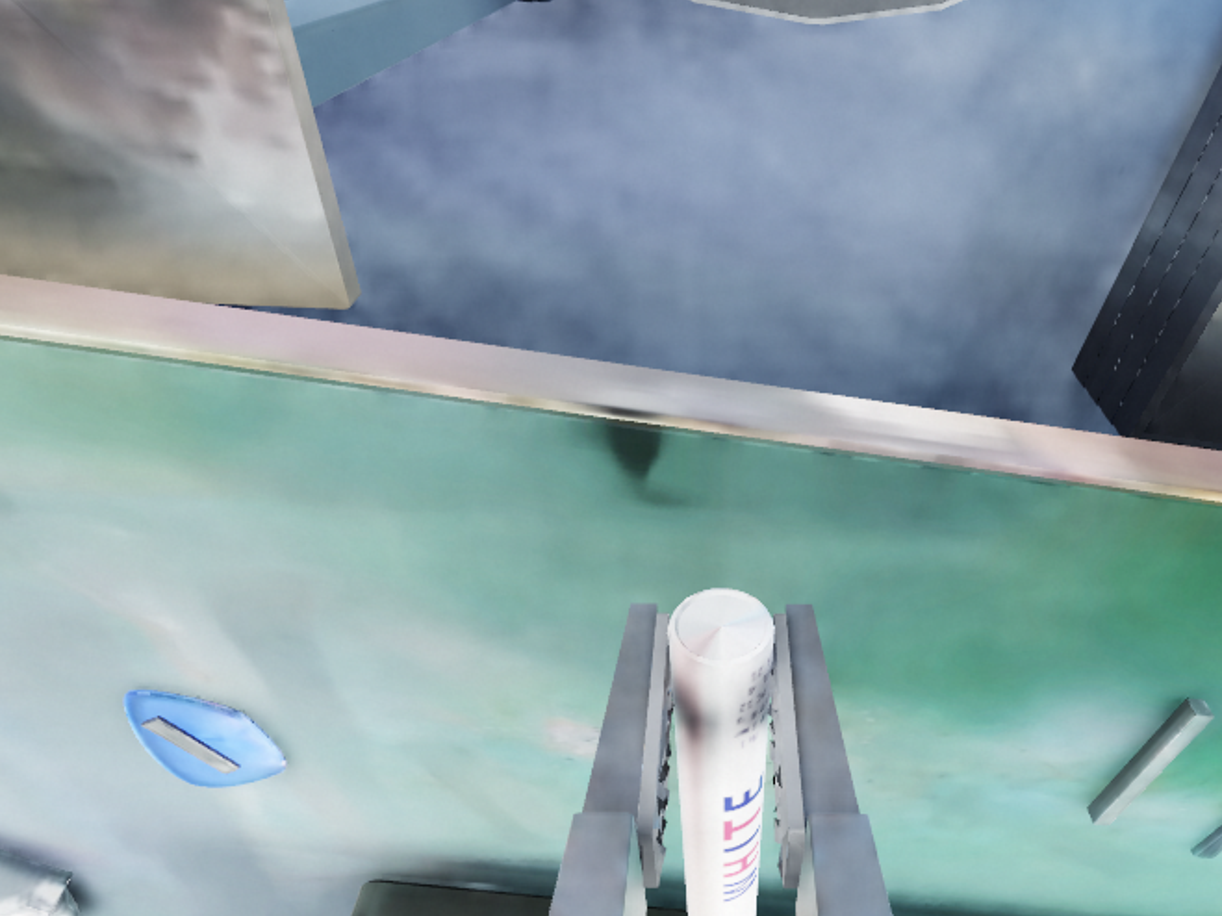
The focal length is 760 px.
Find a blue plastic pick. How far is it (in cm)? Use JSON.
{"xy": [241, 735], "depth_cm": 19.2}
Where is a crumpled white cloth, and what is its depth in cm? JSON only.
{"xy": [30, 903], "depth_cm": 22.9}
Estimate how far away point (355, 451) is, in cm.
14.0
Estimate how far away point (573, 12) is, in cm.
72.1
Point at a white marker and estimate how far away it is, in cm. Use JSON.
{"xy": [729, 818], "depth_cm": 13.7}
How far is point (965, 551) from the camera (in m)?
0.157
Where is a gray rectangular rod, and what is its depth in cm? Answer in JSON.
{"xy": [1196, 709], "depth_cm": 18.5}
